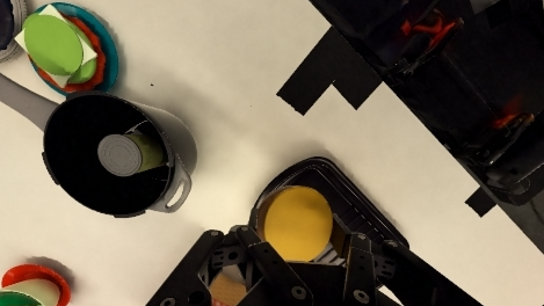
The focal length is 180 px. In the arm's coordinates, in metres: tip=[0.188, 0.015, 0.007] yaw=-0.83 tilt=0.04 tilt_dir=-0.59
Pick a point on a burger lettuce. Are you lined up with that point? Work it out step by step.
Burger lettuce: pixel (46, 50)
Going straight down, the gripper lands at: (282, 191)
Offset right in the image ≈ -0.267 m
Offset up in the image ≈ 0.144 m
Image right, in the arm's axes = (cos(yaw), sin(yaw)) = (cos(-0.83), sin(-0.83)) = (0.675, -0.738)
Image up, in the arm's axes = (-sin(yaw), cos(yaw)) = (0.738, 0.675)
Move = offset right * image right + offset up * image up = -0.267 * (0.675, -0.738) + 0.144 * (0.738, 0.675) = (-0.074, 0.294) m
Target = tip + move = (0.188, 0.015) + (-0.074, 0.294) = (0.114, 0.309) m
Distance to move = sqrt((-0.074)^2 + 0.294^2) = 0.303 m
Lined up (within 0.02 m)? 0.303 >= 0.02, so no
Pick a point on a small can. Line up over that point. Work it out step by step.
Small can: pixel (128, 146)
Going straight down, the gripper lands at: (282, 191)
Offset right in the image ≈ -0.169 m
Offset up in the image ≈ 0.053 m
Image right, in the arm's axes = (cos(yaw), sin(yaw)) = (cos(-0.83), sin(-0.83)) = (0.675, -0.738)
Image up, in the arm's axes = (-sin(yaw), cos(yaw)) = (0.738, 0.675)
Move = offset right * image right + offset up * image up = -0.169 * (0.675, -0.738) + 0.053 * (0.738, 0.675) = (-0.075, 0.160) m
Target = tip + move = (0.188, 0.015) + (-0.075, 0.160) = (0.113, 0.175) m
Distance to move = sqrt((-0.075)^2 + 0.160^2) = 0.177 m
Lined up already (within 0.02 m)? 0.177 >= 0.02, so no
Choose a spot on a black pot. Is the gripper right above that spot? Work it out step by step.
Black pot: pixel (82, 133)
Going straight down, the gripper lands at: (282, 191)
Offset right in the image ≈ -0.221 m
Offset up in the image ≈ 0.062 m
Image right, in the arm's axes = (cos(yaw), sin(yaw)) = (cos(-0.83), sin(-0.83)) = (0.675, -0.738)
Image up, in the arm's axes = (-sin(yaw), cos(yaw)) = (0.738, 0.675)
Move = offset right * image right + offset up * image up = -0.221 * (0.675, -0.738) + 0.062 * (0.738, 0.675) = (-0.103, 0.205) m
Target = tip + move = (0.188, 0.015) + (-0.103, 0.205) = (0.085, 0.220) m
Distance to move = sqrt((-0.103)^2 + 0.205^2) = 0.229 m
Lined up (within 0.02 m)? 0.229 >= 0.02, so no
